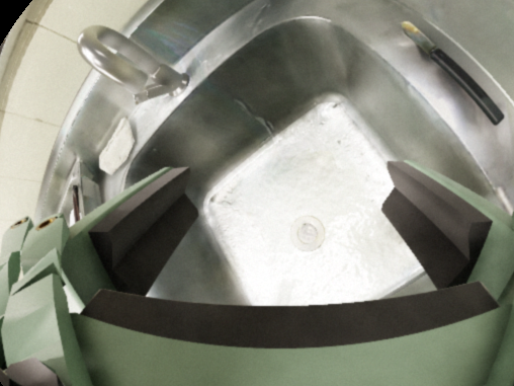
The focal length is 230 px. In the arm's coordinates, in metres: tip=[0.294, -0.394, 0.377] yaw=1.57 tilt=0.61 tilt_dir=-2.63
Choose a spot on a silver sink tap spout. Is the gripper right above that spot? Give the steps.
Silver sink tap spout: pixel (95, 51)
Going straight down, the gripper lands at: (352, 215)
Error right in the picture: about -0.180 m
Error up in the picture: about 0.151 m
Picture right, in the arm's axes = (cos(yaw), sin(yaw)) = (cos(1.57), sin(1.57)) = (0.001, 1.000)
Picture up, in the arm's axes = (-sin(yaw), cos(yaw)) = (-1.000, 0.001)
Move = error right * picture right + error up * picture up = -0.180 * (0.001, 1.000) + 0.151 * (-1.000, 0.001) = (-0.151, -0.180) m
Target = tip + move = (0.294, -0.394) + (-0.151, -0.180) = (0.143, -0.574) m
Length of the move = sqrt((-0.151)^2 + (-0.180)^2) = 0.235 m
Lined up (within 0.02 m)? 0.235 >= 0.02, so no
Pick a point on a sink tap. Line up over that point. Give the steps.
Sink tap: pixel (175, 84)
Going straight down, the gripper lands at: (352, 215)
Error right in the picture: about -0.242 m
Error up in the picture: about 0.222 m
Picture right, in the arm's axes = (cos(yaw), sin(yaw)) = (cos(1.57), sin(1.57)) = (0.001, 1.000)
Picture up, in the arm's axes = (-sin(yaw), cos(yaw)) = (-1.000, 0.001)
Move = error right * picture right + error up * picture up = -0.242 * (0.001, 1.000) + 0.222 * (-1.000, 0.001) = (-0.222, -0.242) m
Target = tip + move = (0.294, -0.394) + (-0.222, -0.242) = (0.072, -0.636) m
Length of the move = sqrt((-0.222)^2 + (-0.242)^2) = 0.328 m
Already lined up (within 0.02 m)? 0.328 >= 0.02, so no
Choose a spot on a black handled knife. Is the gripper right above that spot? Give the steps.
Black handled knife: pixel (496, 119)
Going straight down, the gripper lands at: (352, 215)
Error right in the picture: about 0.200 m
Error up in the picture: about 0.085 m
Picture right, in the arm's axes = (cos(yaw), sin(yaw)) = (cos(1.57), sin(1.57)) = (0.001, 1.000)
Picture up, in the arm's axes = (-sin(yaw), cos(yaw)) = (-1.000, 0.001)
Move = error right * picture right + error up * picture up = 0.200 * (0.001, 1.000) + 0.085 * (-1.000, 0.001) = (-0.085, 0.200) m
Target = tip + move = (0.294, -0.394) + (-0.085, 0.200) = (0.209, -0.194) m
Length of the move = sqrt((-0.085)^2 + 0.200^2) = 0.217 m
Lined up (within 0.02 m)? 0.217 >= 0.02, so no
